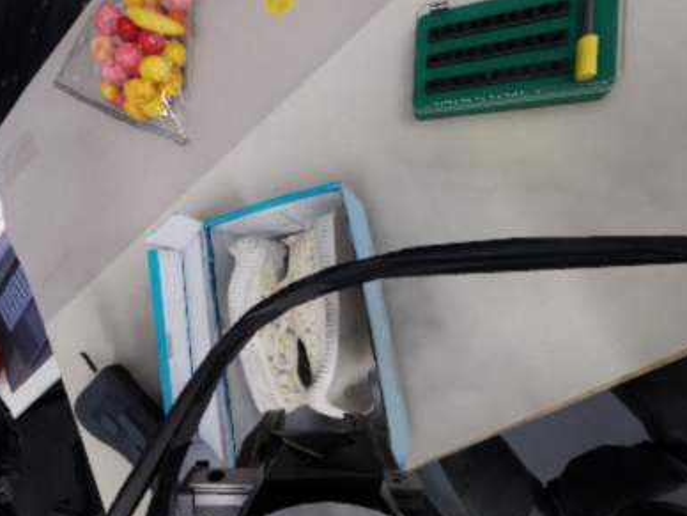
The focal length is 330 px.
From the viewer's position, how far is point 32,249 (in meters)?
0.506

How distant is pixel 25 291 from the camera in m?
0.709

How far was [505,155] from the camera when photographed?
0.325 meters

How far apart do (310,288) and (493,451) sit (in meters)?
0.488

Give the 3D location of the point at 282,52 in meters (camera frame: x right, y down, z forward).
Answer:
(-0.079, -0.248, 0.395)

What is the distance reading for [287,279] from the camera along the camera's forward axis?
0.314 metres

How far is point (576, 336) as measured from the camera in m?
0.303

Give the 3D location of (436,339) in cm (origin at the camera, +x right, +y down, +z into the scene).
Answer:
(8.2, 7.7, 33.0)

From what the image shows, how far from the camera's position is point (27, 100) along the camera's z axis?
533mm

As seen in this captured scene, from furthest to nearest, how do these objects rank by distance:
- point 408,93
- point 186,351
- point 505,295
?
point 186,351 > point 408,93 > point 505,295

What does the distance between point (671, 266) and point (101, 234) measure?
0.643 meters

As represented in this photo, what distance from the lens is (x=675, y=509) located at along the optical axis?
35.5cm

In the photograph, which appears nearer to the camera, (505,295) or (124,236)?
(505,295)

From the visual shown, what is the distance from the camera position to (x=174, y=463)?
0.256 ft

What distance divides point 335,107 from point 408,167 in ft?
0.356

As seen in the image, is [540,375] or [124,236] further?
[124,236]

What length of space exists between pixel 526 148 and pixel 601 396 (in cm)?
92.9

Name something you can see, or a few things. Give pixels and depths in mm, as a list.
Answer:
- green screwdriver bit case [576,61]: 289 mm
